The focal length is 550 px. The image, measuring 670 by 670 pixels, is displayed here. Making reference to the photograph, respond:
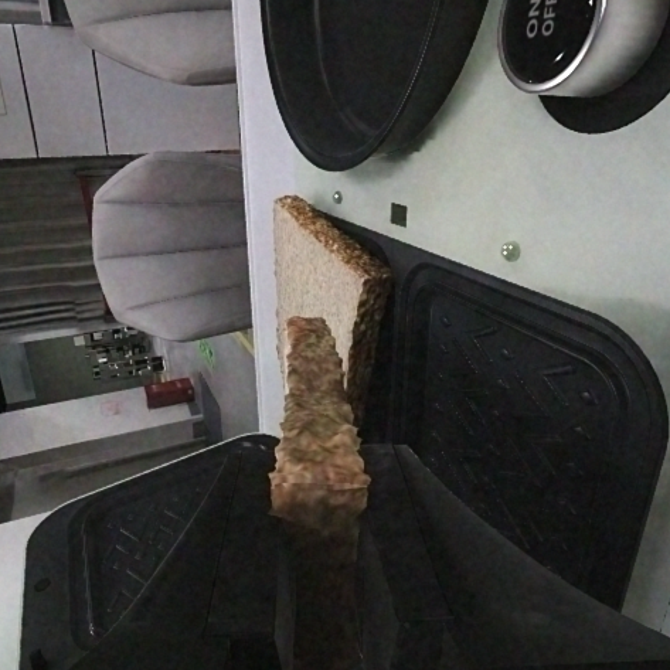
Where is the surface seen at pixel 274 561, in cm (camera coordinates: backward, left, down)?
(-7.8, 0.9, 3.2)

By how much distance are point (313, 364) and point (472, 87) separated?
0.354 ft

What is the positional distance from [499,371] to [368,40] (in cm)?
16.1

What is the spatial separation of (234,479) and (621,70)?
12.3 centimetres

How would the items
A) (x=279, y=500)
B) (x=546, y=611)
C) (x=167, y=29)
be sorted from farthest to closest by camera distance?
1. (x=167, y=29)
2. (x=279, y=500)
3. (x=546, y=611)

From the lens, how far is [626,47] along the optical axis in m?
0.121

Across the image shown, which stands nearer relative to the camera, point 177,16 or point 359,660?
point 359,660

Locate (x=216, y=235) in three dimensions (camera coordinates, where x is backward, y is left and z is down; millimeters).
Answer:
(-1469, 325, -268)

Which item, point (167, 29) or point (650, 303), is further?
point (167, 29)

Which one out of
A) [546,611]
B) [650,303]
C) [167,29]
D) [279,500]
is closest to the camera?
[546,611]

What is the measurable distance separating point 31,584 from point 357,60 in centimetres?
31.5

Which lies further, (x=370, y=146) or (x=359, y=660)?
(x=370, y=146)

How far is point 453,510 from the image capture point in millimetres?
90

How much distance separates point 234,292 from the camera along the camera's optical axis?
146.6 centimetres

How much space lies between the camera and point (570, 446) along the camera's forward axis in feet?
0.576

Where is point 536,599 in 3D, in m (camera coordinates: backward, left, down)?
(-0.069, -0.025, 0.033)

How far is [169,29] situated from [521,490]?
980 millimetres

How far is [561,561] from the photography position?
0.187 metres

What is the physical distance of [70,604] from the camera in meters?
0.269

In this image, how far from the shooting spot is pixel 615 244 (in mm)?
143

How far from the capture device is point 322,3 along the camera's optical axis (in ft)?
0.922

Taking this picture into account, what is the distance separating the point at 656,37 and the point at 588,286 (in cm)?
6.0

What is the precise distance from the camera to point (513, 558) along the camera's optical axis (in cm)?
7.7
